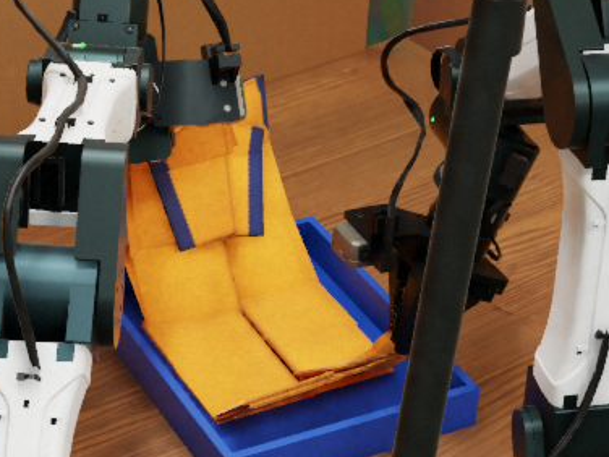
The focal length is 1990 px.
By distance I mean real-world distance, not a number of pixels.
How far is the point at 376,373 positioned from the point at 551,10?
0.490m

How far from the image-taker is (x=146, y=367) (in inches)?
65.57

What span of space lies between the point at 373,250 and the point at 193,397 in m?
0.219

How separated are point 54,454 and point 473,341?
66.0cm

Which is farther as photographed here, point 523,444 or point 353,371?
point 353,371

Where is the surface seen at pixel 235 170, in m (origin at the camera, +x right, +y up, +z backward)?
(-0.063, 0.053, -1.827)

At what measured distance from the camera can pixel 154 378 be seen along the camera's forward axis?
5.426ft

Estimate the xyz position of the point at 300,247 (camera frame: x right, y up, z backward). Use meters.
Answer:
(-0.004, -0.017, -1.830)

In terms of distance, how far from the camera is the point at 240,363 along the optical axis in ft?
5.583

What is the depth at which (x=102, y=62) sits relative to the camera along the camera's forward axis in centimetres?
140.0

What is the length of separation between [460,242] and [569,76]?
21.4 centimetres

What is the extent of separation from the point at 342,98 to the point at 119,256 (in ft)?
3.145

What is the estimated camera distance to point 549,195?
6.558 ft

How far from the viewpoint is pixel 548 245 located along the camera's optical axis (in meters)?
1.917

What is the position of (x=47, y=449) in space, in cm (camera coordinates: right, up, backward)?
(-15.1, -13.1, -118.5)

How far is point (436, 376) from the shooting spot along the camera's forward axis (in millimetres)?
1169

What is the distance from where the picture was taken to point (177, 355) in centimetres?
170.7

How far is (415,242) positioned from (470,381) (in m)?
0.135

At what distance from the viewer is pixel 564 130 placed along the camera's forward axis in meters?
1.307
